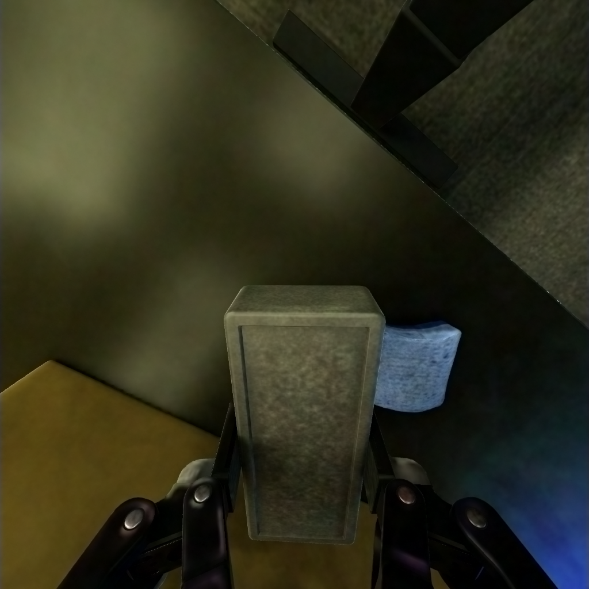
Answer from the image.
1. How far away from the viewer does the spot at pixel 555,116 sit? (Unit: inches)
roughly 29.0 in
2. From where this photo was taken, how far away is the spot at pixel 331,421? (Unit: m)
roughly 0.103 m
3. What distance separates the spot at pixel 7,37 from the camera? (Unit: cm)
roughly 14.4 cm
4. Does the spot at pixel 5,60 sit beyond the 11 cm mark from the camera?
yes
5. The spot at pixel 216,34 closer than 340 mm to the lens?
yes
